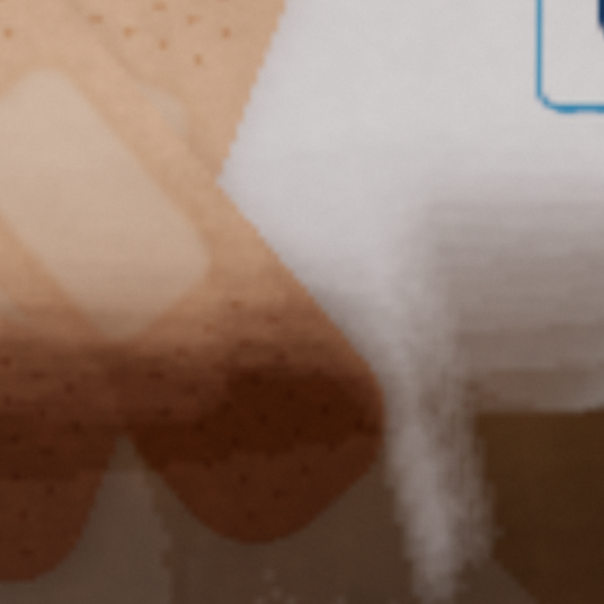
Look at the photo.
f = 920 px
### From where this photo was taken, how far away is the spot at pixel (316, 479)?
Maybe 0.060 m.

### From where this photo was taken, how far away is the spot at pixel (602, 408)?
Maybe 0.061 m.

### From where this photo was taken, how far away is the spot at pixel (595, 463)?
Maybe 0.061 m.

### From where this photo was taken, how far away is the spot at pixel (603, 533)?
Maybe 0.061 m.

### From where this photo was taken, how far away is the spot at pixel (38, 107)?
Maybe 0.058 m.

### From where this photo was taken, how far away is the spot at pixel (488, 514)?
Maybe 0.061 m.

